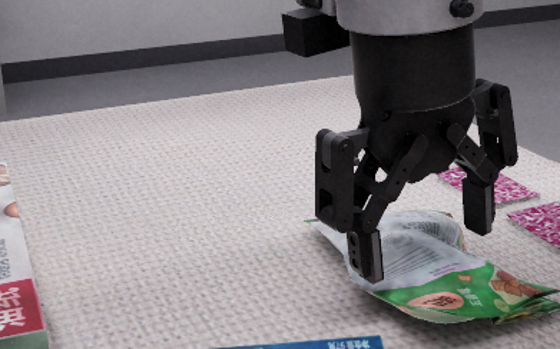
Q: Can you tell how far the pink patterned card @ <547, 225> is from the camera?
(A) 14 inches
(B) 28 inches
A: B
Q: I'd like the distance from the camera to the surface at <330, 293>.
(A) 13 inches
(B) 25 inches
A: B
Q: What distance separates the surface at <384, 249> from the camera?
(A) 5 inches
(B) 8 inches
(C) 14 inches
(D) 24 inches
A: D
